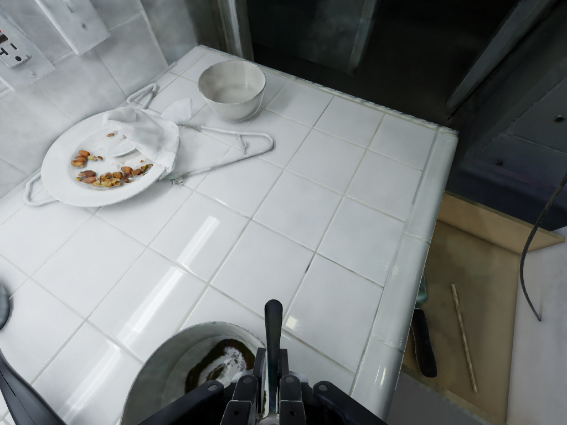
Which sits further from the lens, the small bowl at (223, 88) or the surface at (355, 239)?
the small bowl at (223, 88)

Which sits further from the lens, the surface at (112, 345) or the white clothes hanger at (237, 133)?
the white clothes hanger at (237, 133)

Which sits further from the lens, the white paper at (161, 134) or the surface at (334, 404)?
the white paper at (161, 134)

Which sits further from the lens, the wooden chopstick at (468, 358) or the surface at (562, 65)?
the surface at (562, 65)

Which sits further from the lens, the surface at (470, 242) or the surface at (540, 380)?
the surface at (470, 242)

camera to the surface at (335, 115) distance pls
45.7 centimeters

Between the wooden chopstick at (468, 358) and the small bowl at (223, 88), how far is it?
70.6 centimeters

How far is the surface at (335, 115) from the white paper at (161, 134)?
32.2 centimeters

